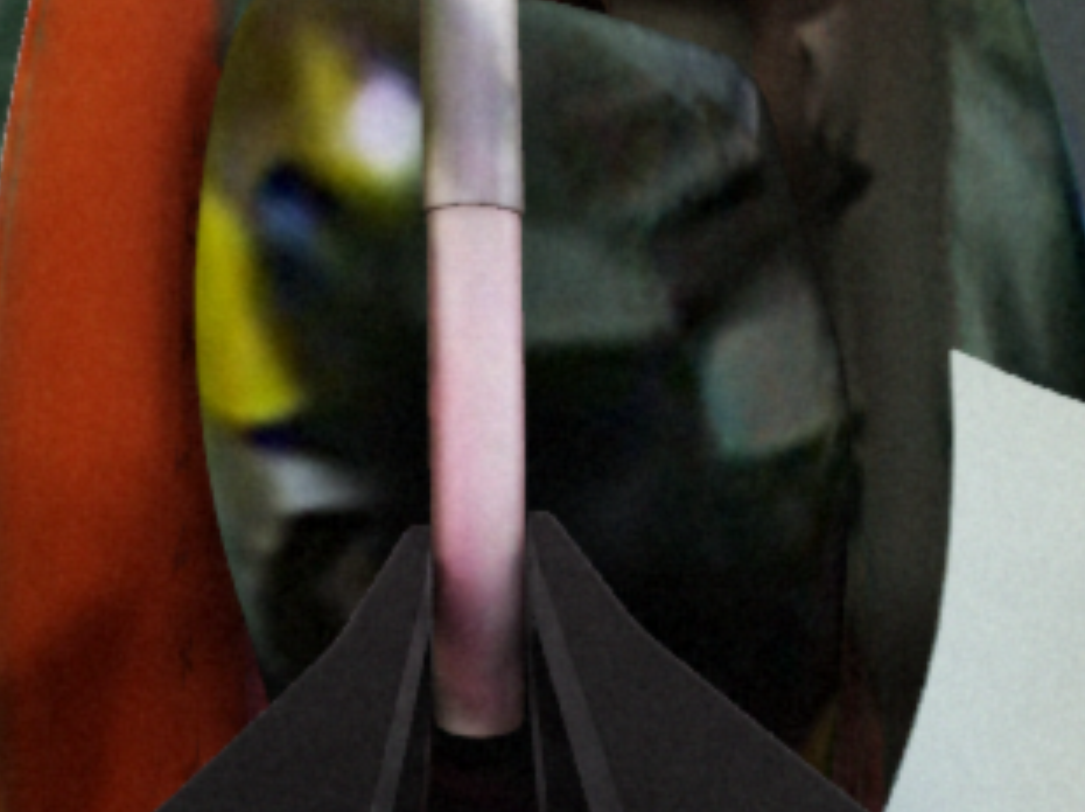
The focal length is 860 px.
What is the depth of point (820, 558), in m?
0.149
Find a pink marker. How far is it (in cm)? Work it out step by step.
Pixel: (477, 267)
Edges: (472, 206), (481, 737)
Apparent size = sqrt((481 - 472)**2 + (737 - 206)**2) = 531 px
Real size ~ 6.7 cm
Distance = focal length * real size / apparent size = 860 * 6.7 / 531 = 10.9 cm
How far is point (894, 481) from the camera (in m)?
0.135
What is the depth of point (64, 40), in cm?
9.9
